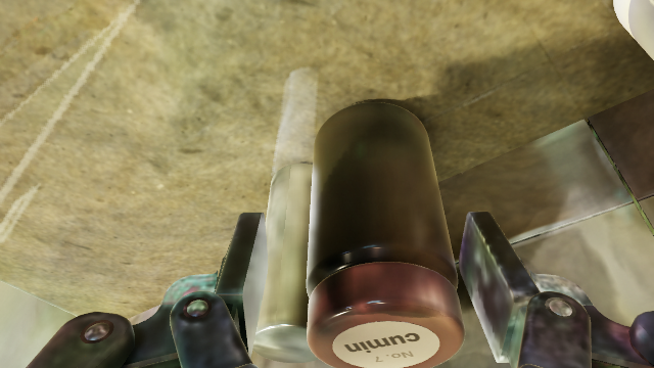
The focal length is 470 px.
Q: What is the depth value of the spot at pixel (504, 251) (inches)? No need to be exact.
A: I'd estimate 5 in.
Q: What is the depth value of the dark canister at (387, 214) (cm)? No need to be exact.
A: It's about 14 cm away.
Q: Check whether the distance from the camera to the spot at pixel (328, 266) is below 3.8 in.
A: no
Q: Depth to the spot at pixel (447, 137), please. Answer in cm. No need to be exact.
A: Maybe 19 cm.
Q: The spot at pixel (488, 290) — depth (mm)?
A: 119 mm, roughly.
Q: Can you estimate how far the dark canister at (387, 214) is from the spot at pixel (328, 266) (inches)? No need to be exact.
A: Looks like 1 in.
